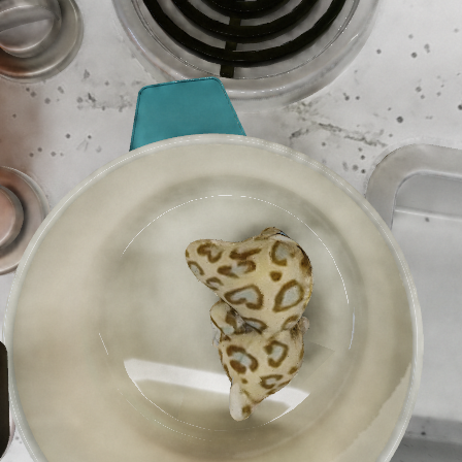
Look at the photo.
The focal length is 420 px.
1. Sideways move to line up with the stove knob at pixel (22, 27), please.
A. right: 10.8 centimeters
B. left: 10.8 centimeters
B.
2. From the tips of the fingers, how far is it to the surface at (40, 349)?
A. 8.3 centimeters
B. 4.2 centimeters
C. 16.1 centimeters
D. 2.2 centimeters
A.
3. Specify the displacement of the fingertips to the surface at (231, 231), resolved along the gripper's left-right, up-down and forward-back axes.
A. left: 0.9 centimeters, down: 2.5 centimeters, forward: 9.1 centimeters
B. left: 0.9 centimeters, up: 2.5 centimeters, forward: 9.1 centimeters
B.
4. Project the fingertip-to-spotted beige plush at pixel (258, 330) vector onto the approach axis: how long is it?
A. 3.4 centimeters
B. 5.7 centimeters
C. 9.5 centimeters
B.
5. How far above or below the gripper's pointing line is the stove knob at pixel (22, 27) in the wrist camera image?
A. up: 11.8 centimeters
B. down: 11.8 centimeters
A.
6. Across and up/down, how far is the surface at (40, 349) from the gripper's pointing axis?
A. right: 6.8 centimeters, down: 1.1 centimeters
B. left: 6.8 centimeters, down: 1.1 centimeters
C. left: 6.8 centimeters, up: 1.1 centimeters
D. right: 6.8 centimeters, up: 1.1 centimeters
B.
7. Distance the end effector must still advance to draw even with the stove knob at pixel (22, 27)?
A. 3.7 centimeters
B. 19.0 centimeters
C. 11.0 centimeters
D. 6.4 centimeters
C.
